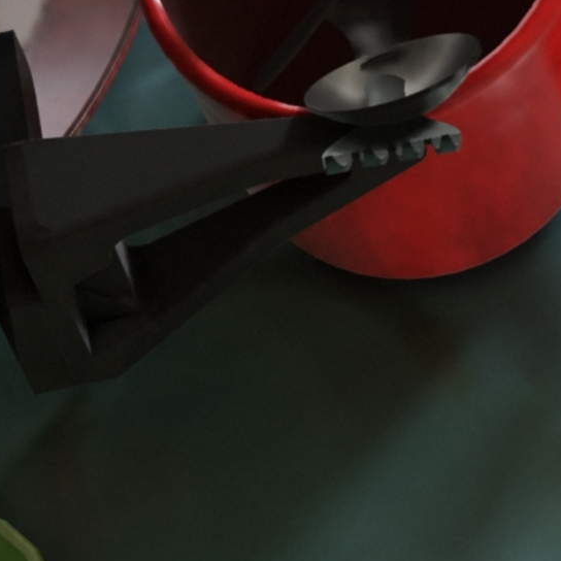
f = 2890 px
> Nearer to camera: the point at (215,358), or the point at (342,164)?
That would be the point at (342,164).
> What's the range from the camera to the point at (358,215)? Answer in centimetres.
Looks like 57.0 centimeters.
> In this picture, how far from the camera is the point at (255,527)? Answer in centimetres.
The camera is 59.7 centimeters from the point at (255,527).
> Looking at this photo, what's the depth of the point at (271,521)? Answer in centimetres.
I'd say 59.7 centimeters.
> Estimate depth: the point at (335,304). Answer in centimetres.
It's about 61.3 centimeters away.
> What's the distance to the point at (253,503) from the camera position? Answer in centimetres.
Somewhere near 59.9 centimeters.
